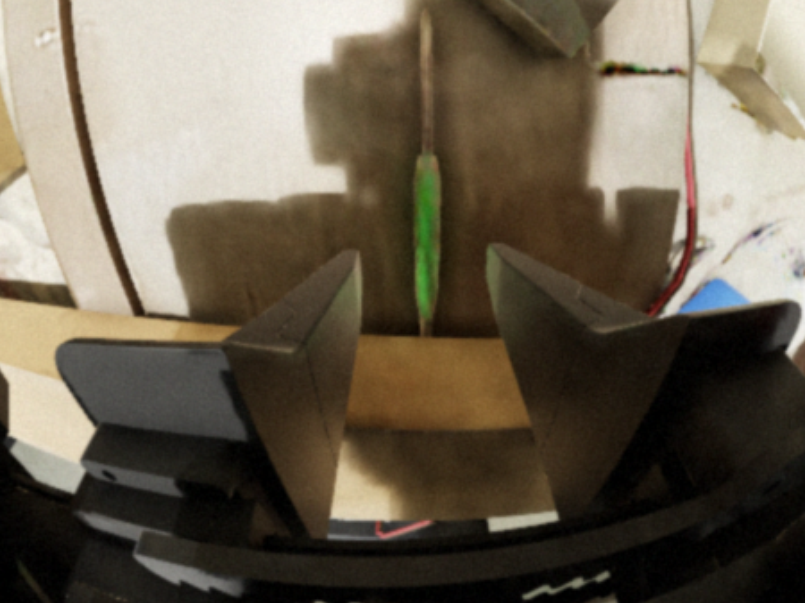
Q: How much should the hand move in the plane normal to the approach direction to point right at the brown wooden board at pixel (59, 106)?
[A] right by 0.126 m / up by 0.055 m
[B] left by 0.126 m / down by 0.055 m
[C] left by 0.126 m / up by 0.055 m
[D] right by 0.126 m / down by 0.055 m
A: [C]
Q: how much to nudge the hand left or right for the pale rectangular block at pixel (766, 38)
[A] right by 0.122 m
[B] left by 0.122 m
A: [A]
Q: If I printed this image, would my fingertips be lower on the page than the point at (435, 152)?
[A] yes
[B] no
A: [A]
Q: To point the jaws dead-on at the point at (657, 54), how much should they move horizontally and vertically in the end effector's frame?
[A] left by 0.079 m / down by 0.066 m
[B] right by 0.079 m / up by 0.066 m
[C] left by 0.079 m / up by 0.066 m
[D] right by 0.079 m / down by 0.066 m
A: [B]
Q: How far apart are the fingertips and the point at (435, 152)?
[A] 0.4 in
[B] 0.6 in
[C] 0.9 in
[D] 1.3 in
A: [D]
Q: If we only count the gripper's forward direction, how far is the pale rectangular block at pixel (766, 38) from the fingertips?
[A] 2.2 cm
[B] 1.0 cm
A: [B]
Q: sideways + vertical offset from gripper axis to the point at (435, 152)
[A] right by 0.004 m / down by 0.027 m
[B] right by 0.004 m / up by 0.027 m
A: [B]
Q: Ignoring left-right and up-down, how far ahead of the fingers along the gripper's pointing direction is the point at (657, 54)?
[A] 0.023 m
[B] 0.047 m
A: [A]
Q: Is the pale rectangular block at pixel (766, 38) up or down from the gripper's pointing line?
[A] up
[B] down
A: [A]
